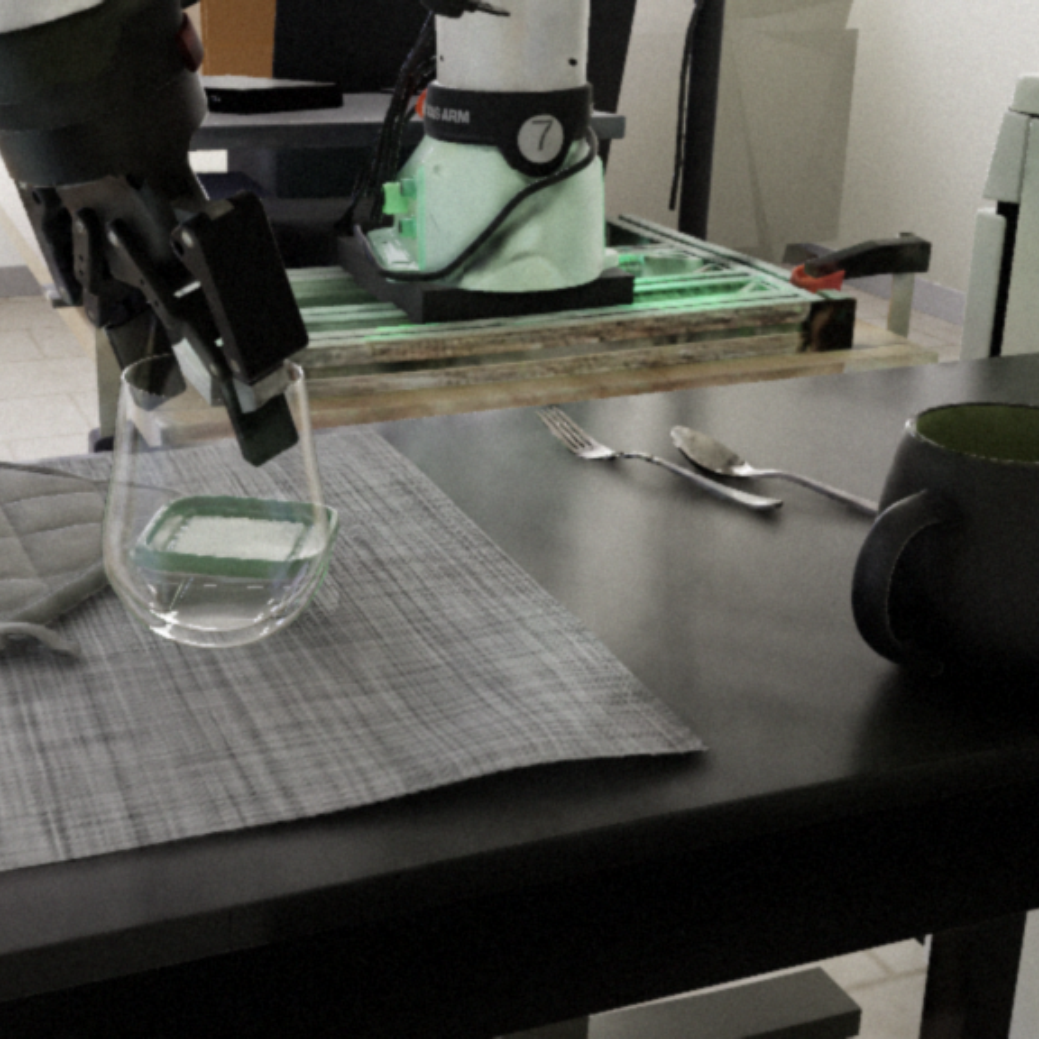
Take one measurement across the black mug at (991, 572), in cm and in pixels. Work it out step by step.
Actual size ≈ 13.3 cm
Edge pixels: (961, 692), (1033, 406)
Size in pixels = √((1033 - 961)² + (692 - 406)²) = 295 px
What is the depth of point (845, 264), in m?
1.333
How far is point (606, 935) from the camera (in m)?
0.658
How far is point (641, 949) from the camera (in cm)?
66.6
